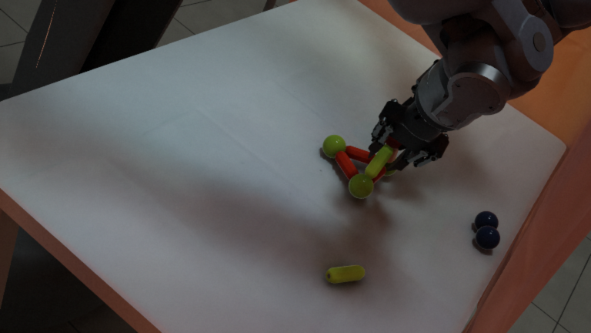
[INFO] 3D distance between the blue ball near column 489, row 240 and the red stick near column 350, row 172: 8.7 in
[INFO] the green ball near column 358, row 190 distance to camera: 36.8 in
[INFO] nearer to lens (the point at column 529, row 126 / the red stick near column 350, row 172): the red stick near column 350, row 172
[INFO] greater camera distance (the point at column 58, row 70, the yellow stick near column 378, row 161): the point at column 58, row 70
